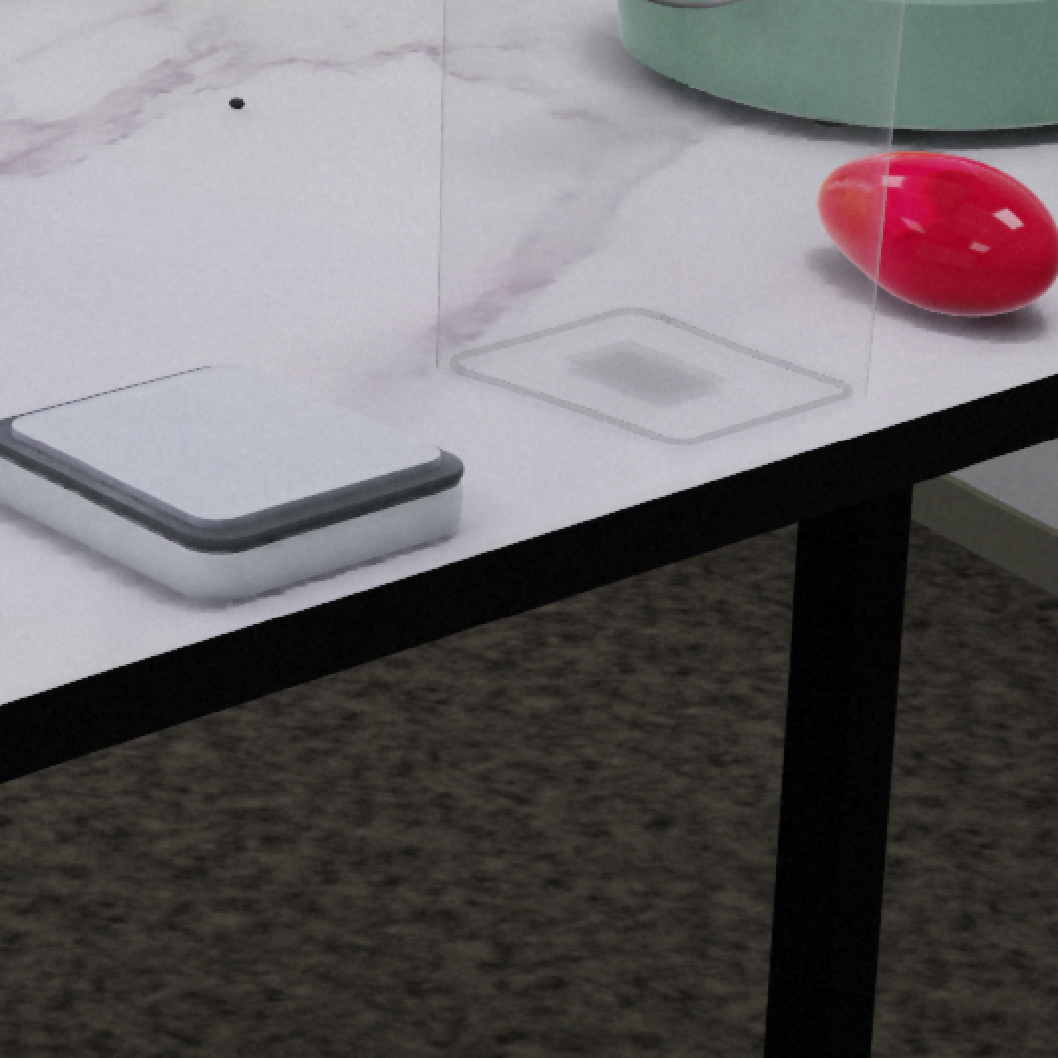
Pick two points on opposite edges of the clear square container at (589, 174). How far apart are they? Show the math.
Real size ~ 16.2 cm
Opposite edges: (441, 144), (886, 190)
Apparent size = sqrt((886 - 441)**2 + (190 - 144)**2) = 447 px
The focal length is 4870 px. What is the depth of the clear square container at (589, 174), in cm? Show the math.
Distance from the camera = focal length * real size / apparent size = 4870 * 16.2 / 447 = 176.5 cm
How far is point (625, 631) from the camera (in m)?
3.65
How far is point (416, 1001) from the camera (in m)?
3.07
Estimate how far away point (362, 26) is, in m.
2.26
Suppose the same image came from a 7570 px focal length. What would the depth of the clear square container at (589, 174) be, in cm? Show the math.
Distance from the camera = focal length * real size / apparent size = 7570 * 16.2 / 447 = 274.3 cm
